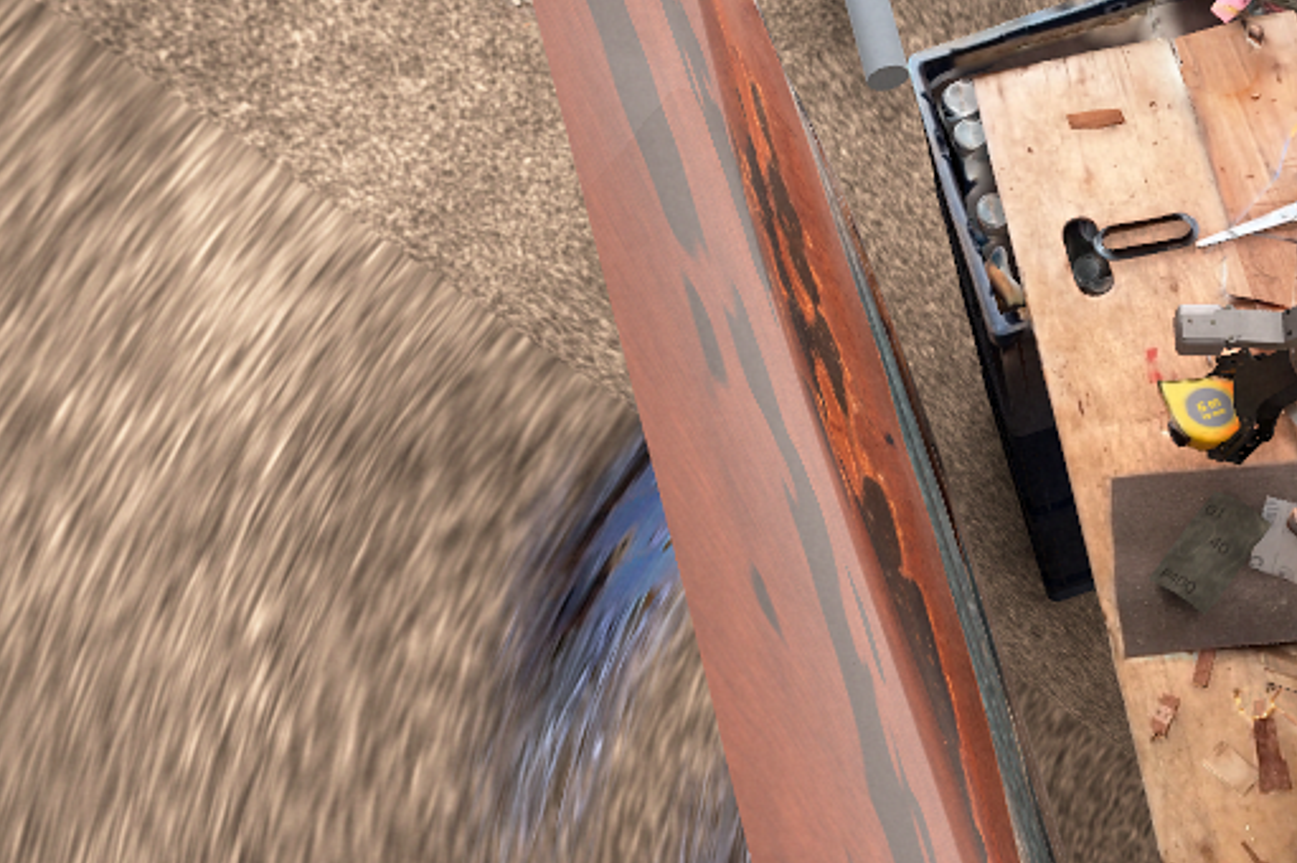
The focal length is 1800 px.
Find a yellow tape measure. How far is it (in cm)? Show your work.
Pixel: (1189, 422)
Edges: (1194, 378), (1203, 451)
Apparent size = √((1203 - 1194)² + (451 - 378)²) = 74 px
True size ≈ 7.1 cm
Depth = focal length × true size / apparent size = 1800 × 7.1 / 74 = 172.7 cm
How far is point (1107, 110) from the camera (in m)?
2.00
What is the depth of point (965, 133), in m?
2.06
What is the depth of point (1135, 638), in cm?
172.0
